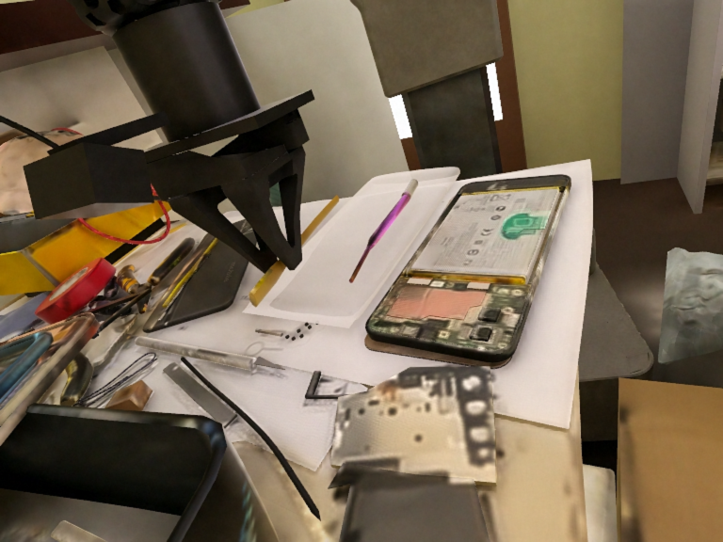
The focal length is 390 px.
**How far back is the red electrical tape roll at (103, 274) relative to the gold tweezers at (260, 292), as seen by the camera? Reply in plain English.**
I'd say 5.0 in.

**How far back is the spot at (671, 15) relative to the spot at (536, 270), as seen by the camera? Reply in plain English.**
I'd say 40.5 in.

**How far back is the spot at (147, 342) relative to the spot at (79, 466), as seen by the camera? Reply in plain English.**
I'd say 4.4 in.

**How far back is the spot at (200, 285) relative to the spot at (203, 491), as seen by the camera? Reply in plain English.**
I'd say 8.9 in.

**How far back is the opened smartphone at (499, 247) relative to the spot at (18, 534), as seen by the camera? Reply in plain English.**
I'd say 2.7 in.

